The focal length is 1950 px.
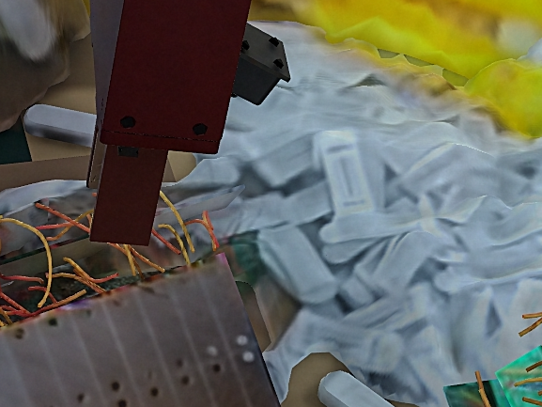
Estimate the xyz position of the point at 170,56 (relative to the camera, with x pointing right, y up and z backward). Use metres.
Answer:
(-0.034, 0.050, -0.670)

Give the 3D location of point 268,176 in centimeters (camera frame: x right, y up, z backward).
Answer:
(-0.1, 1.4, -102.5)

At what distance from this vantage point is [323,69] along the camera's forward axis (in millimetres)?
1108

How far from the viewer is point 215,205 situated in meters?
0.992

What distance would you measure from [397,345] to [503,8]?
0.281 metres

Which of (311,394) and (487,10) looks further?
(487,10)

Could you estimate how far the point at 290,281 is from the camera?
975 millimetres

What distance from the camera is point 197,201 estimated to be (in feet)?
3.184

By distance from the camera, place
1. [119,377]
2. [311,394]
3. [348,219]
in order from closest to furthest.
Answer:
[119,377]
[311,394]
[348,219]

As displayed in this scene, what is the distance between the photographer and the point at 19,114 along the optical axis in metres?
1.068

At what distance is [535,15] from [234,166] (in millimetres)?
225

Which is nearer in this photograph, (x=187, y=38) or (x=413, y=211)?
(x=187, y=38)

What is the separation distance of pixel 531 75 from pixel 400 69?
75 millimetres

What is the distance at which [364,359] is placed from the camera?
3.110 feet

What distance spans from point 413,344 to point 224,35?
1.019ft

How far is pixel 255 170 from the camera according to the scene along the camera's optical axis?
1.027m

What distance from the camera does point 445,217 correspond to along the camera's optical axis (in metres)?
1.001
